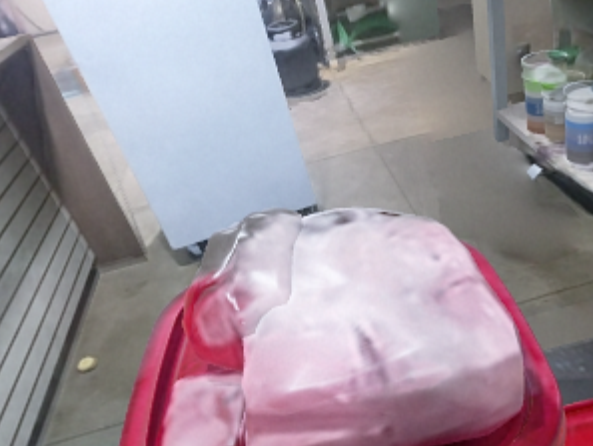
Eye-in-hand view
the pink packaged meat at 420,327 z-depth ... 18.4 centimetres
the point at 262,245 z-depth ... 24.1 centimetres
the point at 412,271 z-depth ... 21.5 centimetres
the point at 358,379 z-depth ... 17.8 centimetres
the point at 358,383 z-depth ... 17.7 centimetres
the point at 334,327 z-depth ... 20.4 centimetres
